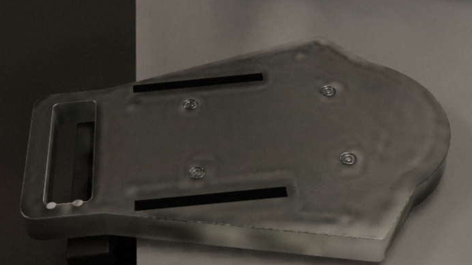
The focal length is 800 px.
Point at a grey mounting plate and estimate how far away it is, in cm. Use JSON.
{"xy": [316, 176], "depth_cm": 50.2}
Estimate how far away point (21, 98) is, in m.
1.654
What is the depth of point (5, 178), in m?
1.481
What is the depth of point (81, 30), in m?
1.822
